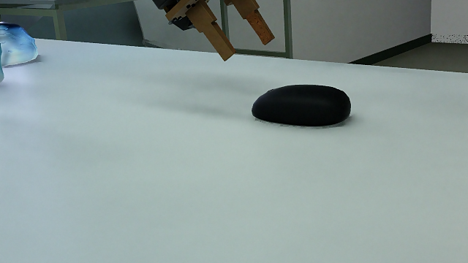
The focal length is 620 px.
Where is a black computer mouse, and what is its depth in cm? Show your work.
Location: (327, 107)
Edges: (253, 105), (350, 105)
Apparent size = 350 - 253 = 97 px
Actual size: about 9.6 cm
Depth = focal length * actual size / apparent size = 620 * 9.6 / 97 = 61.4 cm
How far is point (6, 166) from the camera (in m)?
0.529
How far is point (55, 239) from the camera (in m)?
0.386
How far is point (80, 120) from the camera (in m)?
0.660
